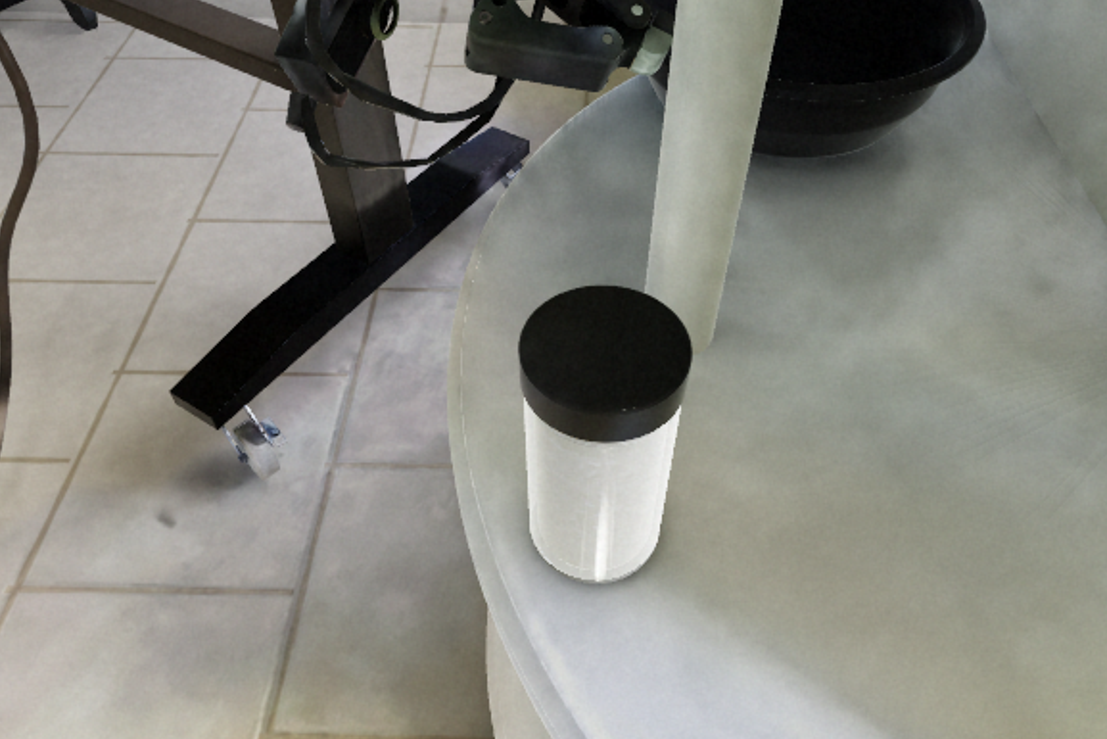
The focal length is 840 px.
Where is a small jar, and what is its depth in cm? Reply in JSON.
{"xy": [586, 488], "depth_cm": 22.3}
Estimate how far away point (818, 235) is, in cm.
37.9
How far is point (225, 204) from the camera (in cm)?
133.1
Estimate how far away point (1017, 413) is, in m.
0.314
